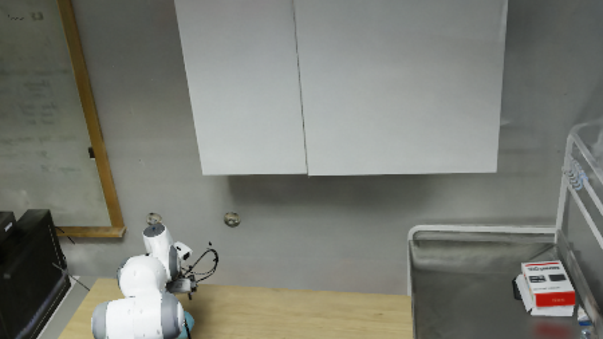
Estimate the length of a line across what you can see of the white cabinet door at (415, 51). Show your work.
True span ~ 60.9 cm
Endpoints: (297, 54), (504, 50)
Span in the image = sqrt((504 - 297)**2 + (54 - 50)**2) = 207 px
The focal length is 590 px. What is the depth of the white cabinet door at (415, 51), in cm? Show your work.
Distance from the camera = focal length * true span / span in the image = 590 * 60.9 / 207 = 173.6 cm
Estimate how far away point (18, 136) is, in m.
2.624
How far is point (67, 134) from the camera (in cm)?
256.4
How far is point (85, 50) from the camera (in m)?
2.379
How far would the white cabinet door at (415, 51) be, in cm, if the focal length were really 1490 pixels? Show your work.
Distance from the camera = focal length * true span / span in the image = 1490 * 60.9 / 207 = 438.4 cm
